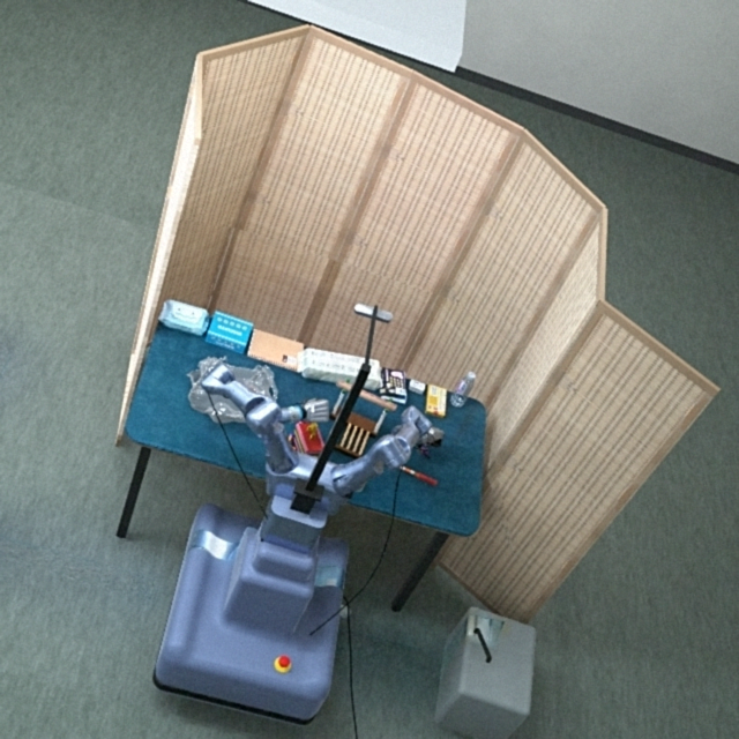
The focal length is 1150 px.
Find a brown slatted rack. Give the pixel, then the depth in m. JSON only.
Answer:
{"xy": [361, 422], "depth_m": 4.558}

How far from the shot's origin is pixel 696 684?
17.073ft

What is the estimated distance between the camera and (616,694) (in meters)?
5.03

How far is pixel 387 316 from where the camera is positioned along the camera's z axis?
3714 mm

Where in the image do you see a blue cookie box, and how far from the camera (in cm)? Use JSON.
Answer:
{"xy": [234, 330], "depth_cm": 463.5}

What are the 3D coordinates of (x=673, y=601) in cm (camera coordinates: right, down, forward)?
(144.7, 110.1, 548.8)

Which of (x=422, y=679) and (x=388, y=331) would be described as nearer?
(x=422, y=679)

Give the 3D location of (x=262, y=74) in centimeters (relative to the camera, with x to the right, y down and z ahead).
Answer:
(-42.2, -116.4, 455.5)

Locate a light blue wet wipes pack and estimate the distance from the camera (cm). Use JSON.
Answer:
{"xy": [194, 318], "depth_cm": 460.8}

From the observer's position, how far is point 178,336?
4583 millimetres

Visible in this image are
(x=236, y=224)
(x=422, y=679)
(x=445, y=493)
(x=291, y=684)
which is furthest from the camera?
(x=236, y=224)

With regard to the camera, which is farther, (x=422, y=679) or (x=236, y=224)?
(x=236, y=224)

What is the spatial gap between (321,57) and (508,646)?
248.3 centimetres

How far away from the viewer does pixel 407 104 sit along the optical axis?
4.67 m

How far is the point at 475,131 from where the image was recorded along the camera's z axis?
463.3 cm

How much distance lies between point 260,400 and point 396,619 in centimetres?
153.8

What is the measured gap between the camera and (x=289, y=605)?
163.50 inches

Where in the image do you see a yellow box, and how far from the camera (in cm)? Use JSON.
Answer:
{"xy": [434, 392], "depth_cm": 481.0}

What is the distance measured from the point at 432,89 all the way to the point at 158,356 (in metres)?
1.51

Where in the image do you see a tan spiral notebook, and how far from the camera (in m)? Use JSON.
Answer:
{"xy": [273, 350], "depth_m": 4.682}

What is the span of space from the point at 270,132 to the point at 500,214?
1036 mm

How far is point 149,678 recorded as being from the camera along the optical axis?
14.420ft
